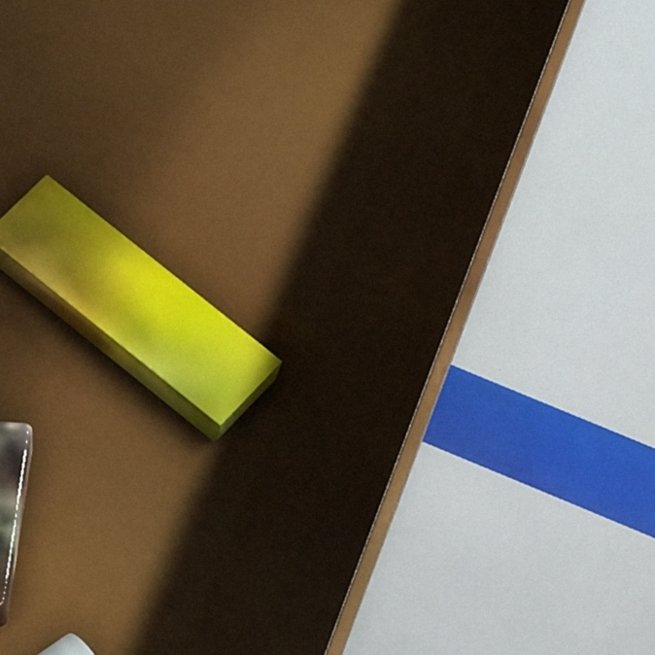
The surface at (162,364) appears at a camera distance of 86 cm.
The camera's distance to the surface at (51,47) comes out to 92 cm.
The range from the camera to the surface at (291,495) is 87 cm.
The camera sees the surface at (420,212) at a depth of 91 cm.
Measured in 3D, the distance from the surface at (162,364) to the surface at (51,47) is 10 cm.
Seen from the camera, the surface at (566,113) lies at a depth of 93 cm.
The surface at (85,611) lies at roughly 85 cm from the camera.
